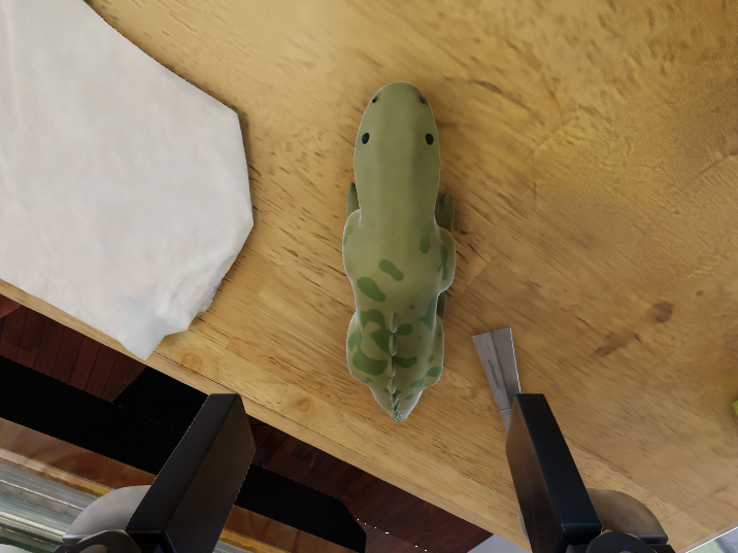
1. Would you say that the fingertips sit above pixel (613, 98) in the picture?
No.
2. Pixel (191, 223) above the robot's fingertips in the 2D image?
Yes.
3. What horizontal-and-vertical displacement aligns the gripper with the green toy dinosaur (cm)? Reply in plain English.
The in-plane displacement between the gripper axis and the green toy dinosaur amounts to 0.1 cm right and 1.8 cm up.
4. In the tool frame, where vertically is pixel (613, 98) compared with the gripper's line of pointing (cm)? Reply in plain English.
The vertical component of pixel (613, 98)'s offset from the gripper axis, in the wrist image, is 7.1 cm up.
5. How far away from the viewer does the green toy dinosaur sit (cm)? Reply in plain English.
The photo places the green toy dinosaur at a depth of 14.0 cm.
